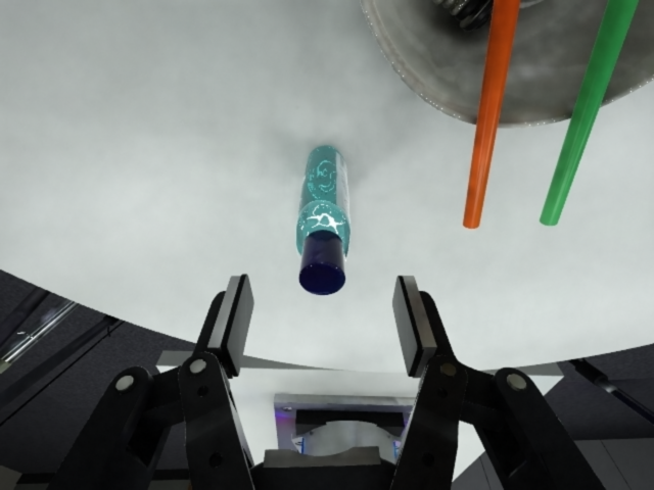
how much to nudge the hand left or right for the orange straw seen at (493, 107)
6.7 centimeters right

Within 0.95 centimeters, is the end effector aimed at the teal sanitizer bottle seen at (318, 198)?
no

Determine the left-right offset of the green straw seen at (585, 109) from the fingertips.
10.4 centimeters right

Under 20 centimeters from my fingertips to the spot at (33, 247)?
no

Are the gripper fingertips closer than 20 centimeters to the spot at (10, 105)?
no

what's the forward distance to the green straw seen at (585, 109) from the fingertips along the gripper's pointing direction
2.6 centimeters

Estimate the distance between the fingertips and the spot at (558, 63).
15.6 centimeters

